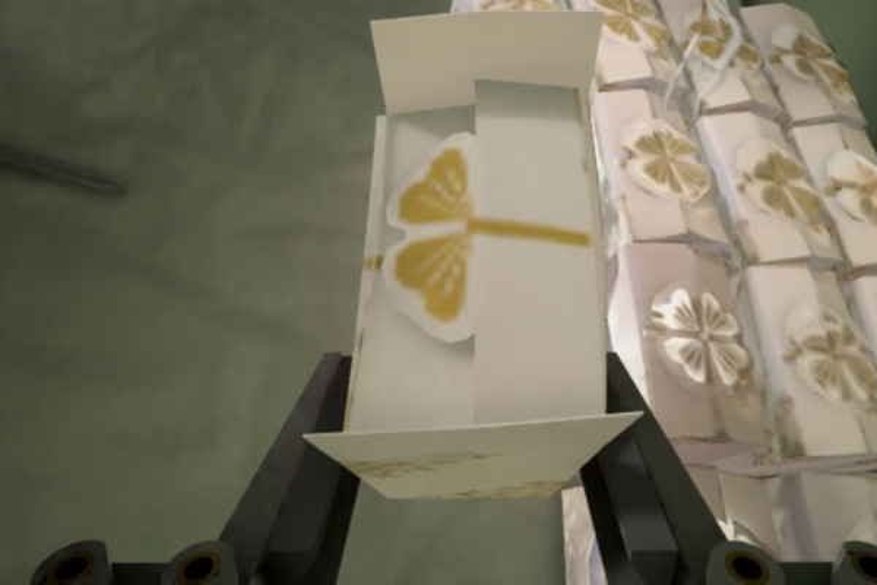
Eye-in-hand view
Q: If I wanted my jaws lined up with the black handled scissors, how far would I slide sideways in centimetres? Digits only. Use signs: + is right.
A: -20.1
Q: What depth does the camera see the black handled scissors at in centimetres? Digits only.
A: 29.5
